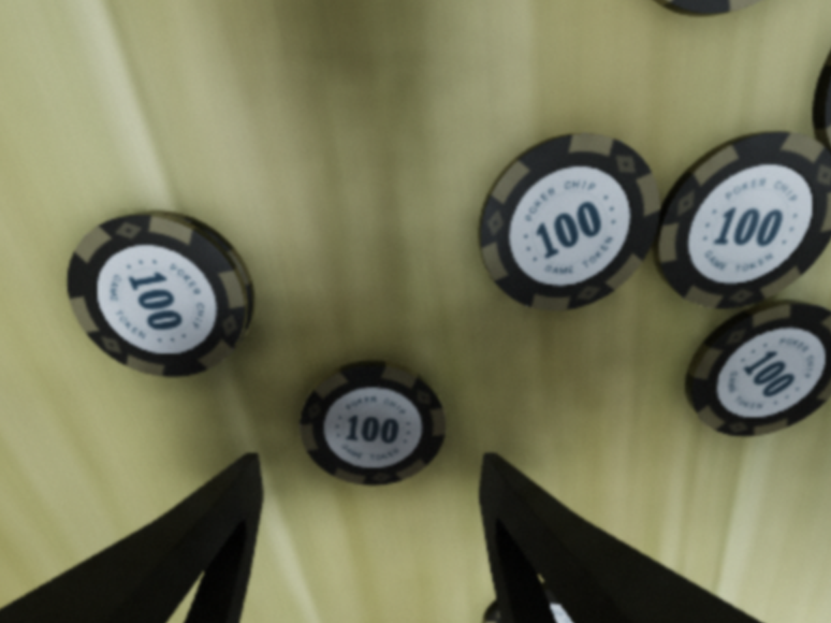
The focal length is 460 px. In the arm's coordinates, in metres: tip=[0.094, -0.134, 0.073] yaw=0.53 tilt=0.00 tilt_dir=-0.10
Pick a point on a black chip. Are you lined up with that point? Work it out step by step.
Black chip: at (347, 427)
Where the gripper would land: (371, 430)
Offset right in the image ~ -0.006 m
Offset up in the image ~ 0.001 m
Image right, in the arm's axes = (cos(yaw), sin(yaw)) = (cos(0.53), sin(0.53)) = (0.863, 0.506)
Image up, in the arm's axes = (-sin(yaw), cos(yaw)) = (-0.506, 0.863)
Move = offset right * image right + offset up * image up = -0.006 * (0.863, 0.506) + 0.001 * (-0.506, 0.863) = (-0.006, -0.002) m
New position = tip + move = (0.094, -0.134) + (-0.006, -0.002) = (0.088, -0.136) m
Length of the move = sqrt((-0.006)**2 + (-0.002)**2) = 0.006 m
Lined up (within 0.02 m)? 0.006 < 0.02, so yes
